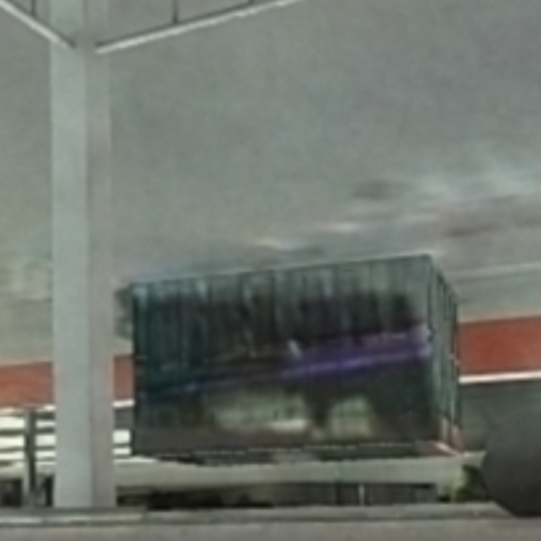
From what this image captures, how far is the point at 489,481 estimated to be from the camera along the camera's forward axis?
36 mm

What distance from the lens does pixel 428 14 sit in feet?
2.436

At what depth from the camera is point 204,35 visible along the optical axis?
75.5cm

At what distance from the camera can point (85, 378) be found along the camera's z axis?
0.332 m

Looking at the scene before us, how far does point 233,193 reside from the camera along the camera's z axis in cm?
111.9

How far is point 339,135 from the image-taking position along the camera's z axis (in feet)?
3.162

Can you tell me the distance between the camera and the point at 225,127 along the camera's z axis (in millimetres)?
931
